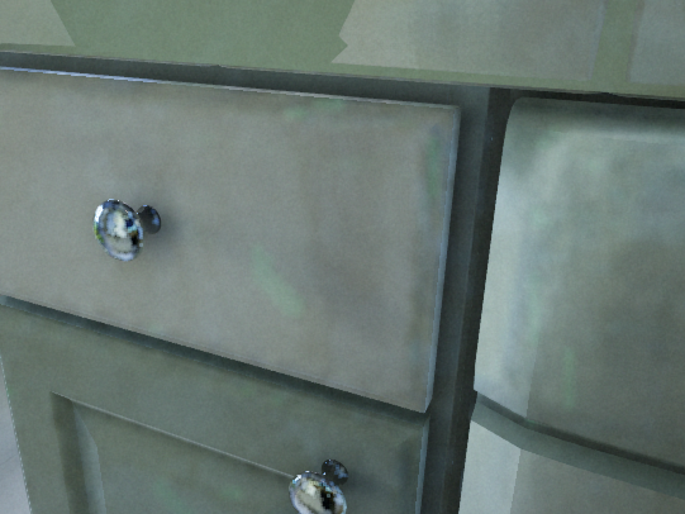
does the drawer @ (x=205, y=176) exceed 70 cm in distance from the camera
A) Yes B) No
Answer:
B
how far away is the spot at (x=667, y=503) from the camera in this shot
A) 38.0 cm B) 22.4 cm C) 64.4 cm
Answer:
B
Measure how much further back the spot at (x=218, y=313) is relative to the spot at (x=326, y=152).
A) 5.6 cm B) 11.1 cm C) 1.5 cm D) 2.9 cm
Answer:
A
Is the separation between the spot at (x=323, y=131) and the camera under 20 cm?
A) No B) Yes
Answer:
A
In this picture, how far from the camera is the spot at (x=296, y=205)?
A) 56.8 cm B) 250.2 cm C) 27.0 cm D) 119.2 cm
Answer:
C
